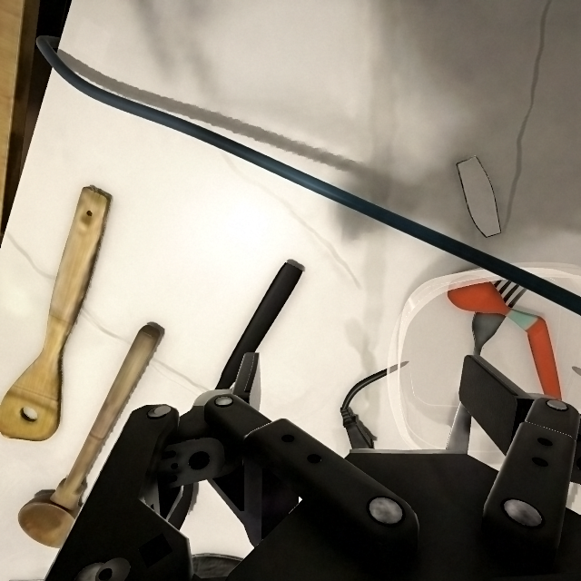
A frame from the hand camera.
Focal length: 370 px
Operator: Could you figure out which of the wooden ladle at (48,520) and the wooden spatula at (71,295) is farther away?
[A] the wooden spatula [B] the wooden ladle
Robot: [B] the wooden ladle
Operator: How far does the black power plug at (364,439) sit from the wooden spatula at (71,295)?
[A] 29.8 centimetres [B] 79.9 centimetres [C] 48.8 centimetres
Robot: [A] 29.8 centimetres
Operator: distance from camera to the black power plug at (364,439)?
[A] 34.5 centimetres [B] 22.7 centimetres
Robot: [A] 34.5 centimetres
